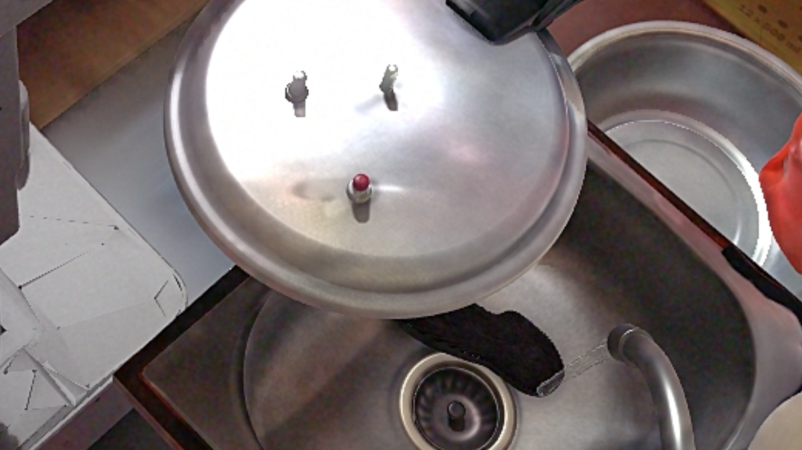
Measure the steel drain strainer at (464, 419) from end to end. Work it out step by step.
Real span ~ 7.5 cm
Endpoints: (424, 379), (488, 443)
Apparent span = sqrt((488 - 424)**2 + (443 - 379)**2) = 91 px
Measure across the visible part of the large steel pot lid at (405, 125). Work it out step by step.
Real span ~ 25.0 cm
Endpoints: (166, 156), (582, 103)
Apparent span = sqrt((582 - 166)**2 + (156 - 103)**2) = 419 px
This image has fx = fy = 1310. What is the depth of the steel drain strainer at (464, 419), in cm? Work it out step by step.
Distance = focal length * real span / apparent span = 1310 * 7.5 / 91 = 108.0 cm
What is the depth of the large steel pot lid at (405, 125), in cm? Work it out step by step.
Distance = focal length * real span / apparent span = 1310 * 25.0 / 419 = 78.2 cm
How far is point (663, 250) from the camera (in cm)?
110.1
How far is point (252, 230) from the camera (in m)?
0.724
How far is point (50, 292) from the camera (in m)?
1.491
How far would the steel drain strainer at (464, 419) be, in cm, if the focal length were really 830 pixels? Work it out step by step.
Distance = focal length * real span / apparent span = 830 * 7.5 / 91 = 68.4 cm
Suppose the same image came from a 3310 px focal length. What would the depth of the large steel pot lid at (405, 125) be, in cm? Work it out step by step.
Distance = focal length * real span / apparent span = 3310 * 25.0 / 419 = 197.5 cm
